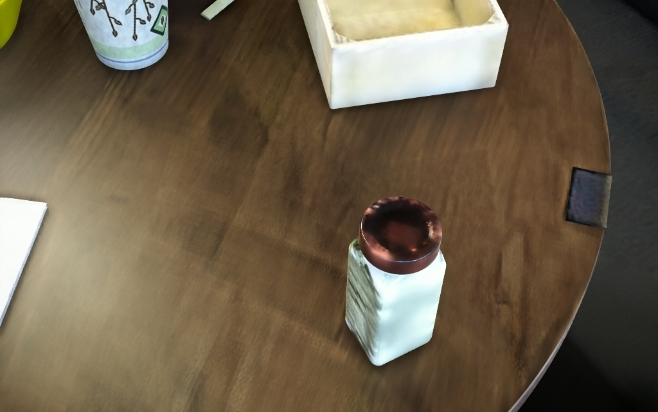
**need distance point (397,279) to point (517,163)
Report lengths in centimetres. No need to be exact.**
21 centimetres

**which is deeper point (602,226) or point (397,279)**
Point (602,226)

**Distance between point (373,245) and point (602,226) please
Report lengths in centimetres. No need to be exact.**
22 centimetres

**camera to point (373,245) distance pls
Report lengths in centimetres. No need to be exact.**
47 centimetres

